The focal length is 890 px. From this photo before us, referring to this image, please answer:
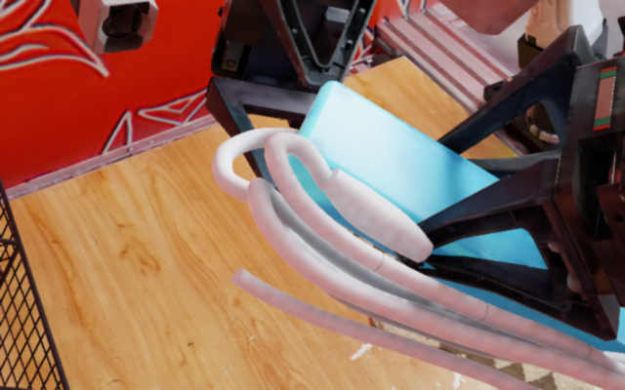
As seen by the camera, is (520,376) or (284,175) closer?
(284,175)

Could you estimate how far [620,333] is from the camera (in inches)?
13.49

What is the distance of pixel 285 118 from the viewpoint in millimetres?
483

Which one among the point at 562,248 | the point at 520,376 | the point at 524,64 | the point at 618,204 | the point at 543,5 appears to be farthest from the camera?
the point at 524,64

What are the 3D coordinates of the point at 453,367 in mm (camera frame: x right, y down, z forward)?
(50, 61, 313)

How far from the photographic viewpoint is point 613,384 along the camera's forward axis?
30.9 centimetres

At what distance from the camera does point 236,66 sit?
49.6 centimetres

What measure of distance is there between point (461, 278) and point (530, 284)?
0.092ft

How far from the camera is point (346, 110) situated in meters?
0.345

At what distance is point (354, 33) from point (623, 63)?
0.148 m

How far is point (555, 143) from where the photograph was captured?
99.1 cm

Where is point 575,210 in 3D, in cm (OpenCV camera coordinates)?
(7.9, 0.5, 26.7)

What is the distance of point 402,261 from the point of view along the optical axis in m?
0.340

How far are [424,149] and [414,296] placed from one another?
7.0 cm

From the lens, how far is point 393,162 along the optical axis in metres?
0.340

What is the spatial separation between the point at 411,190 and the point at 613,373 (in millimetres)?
96

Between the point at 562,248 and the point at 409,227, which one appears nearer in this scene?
the point at 562,248

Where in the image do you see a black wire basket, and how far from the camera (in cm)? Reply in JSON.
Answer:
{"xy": [9, 241], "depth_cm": 47.2}
